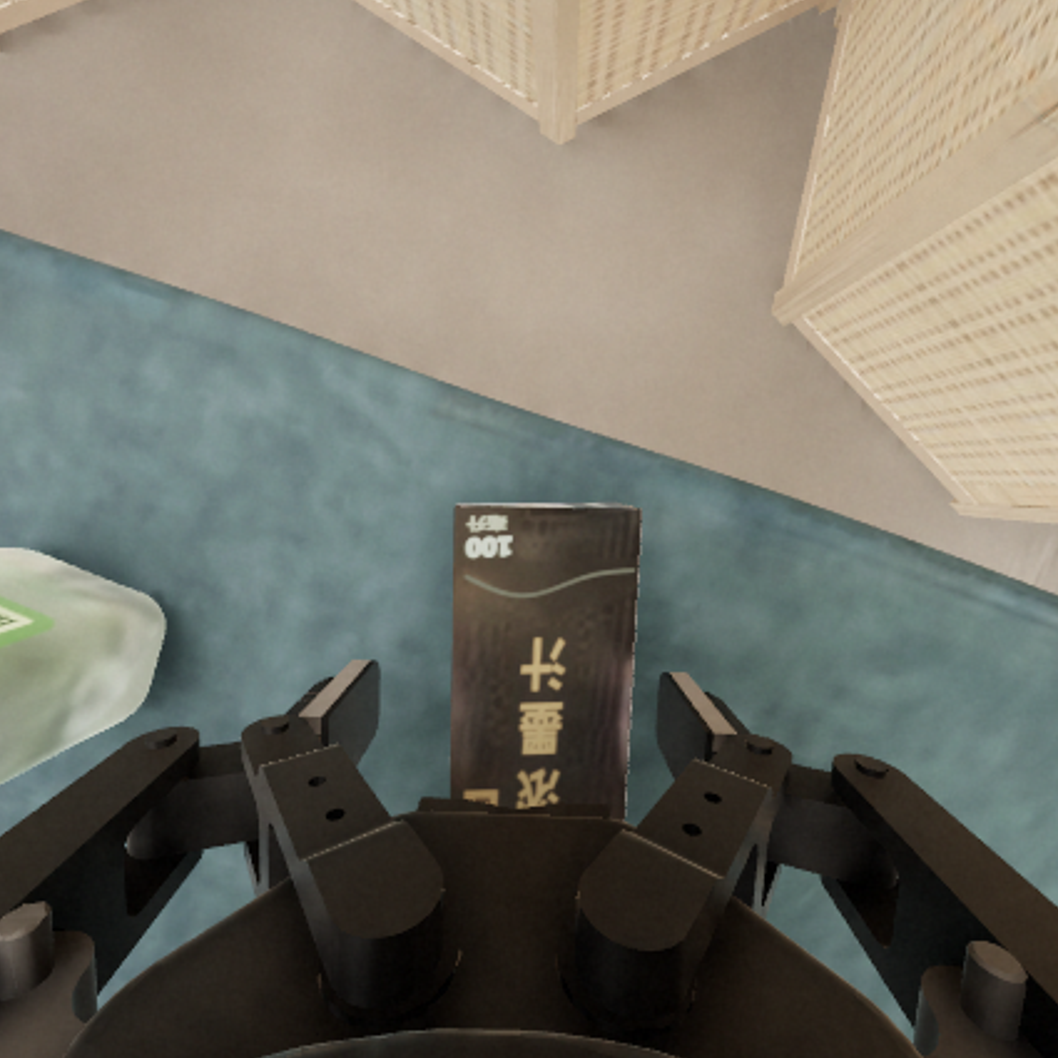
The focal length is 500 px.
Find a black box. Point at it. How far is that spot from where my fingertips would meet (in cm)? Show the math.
Where the fingertips would meet: pixel (518, 694), depth ≈ 14.9 cm
Black box: pixel (546, 601), depth ≈ 12.9 cm
Forward = object depth - fingertip depth = 12.9 - 14.9 = -2.0 cm
Right of the fingertips ≈ 0.7 cm
Down from the fingertips ≈ -3.0 cm
Distance = √(forward² + right² + down²) = √((-2.0)² + 0.7² + (-3.0)²) = 3.7 cm
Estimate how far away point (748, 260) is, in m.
0.856
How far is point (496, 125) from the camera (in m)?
0.837
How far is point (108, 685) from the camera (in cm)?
14.7
